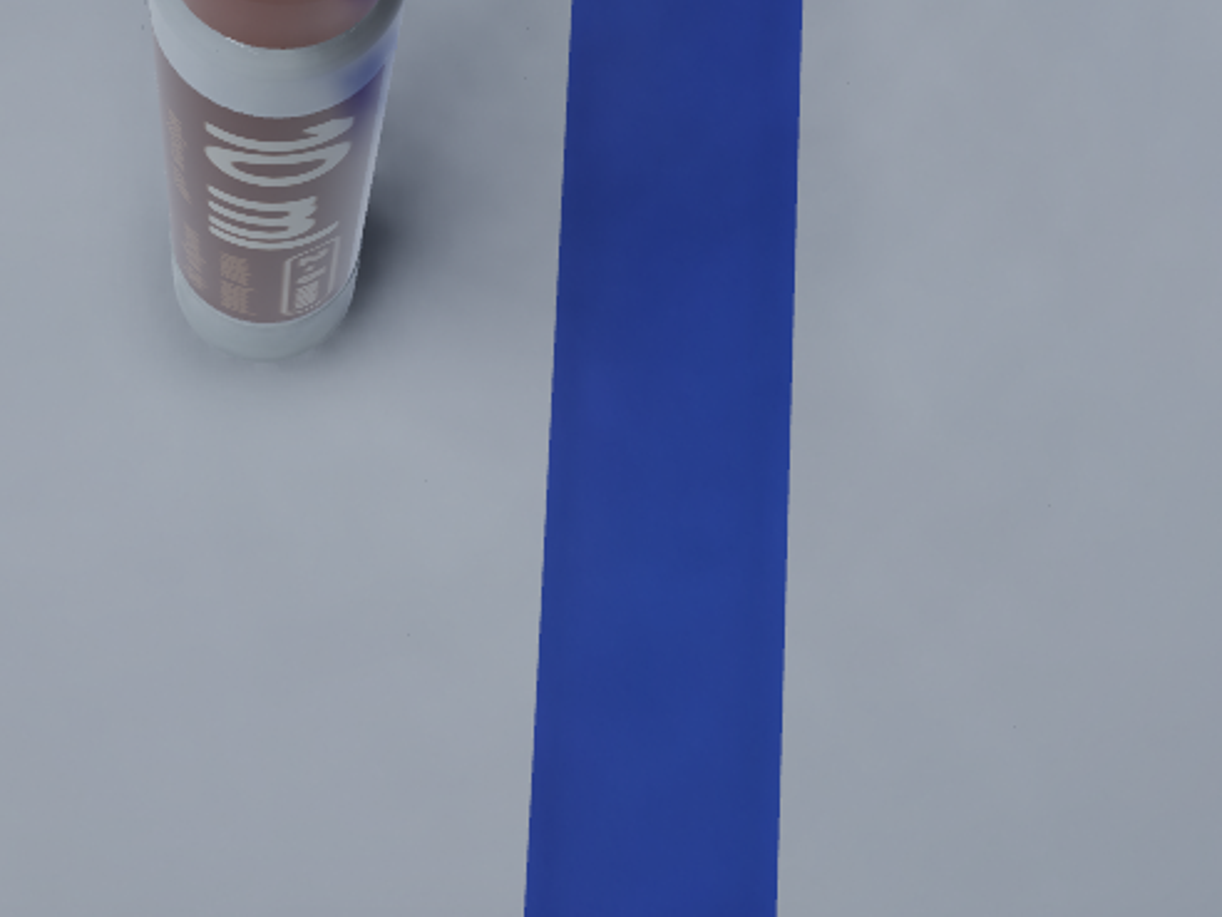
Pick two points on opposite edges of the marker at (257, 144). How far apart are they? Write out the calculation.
Actual span ≈ 1.6 cm
Edge pixels: (161, 139), (377, 151)
Span in pixels = √((377 - 161)² + (151 - 139)²) = 216 px
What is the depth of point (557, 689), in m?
0.25
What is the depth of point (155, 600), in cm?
24.8
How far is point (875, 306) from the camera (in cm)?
26.4
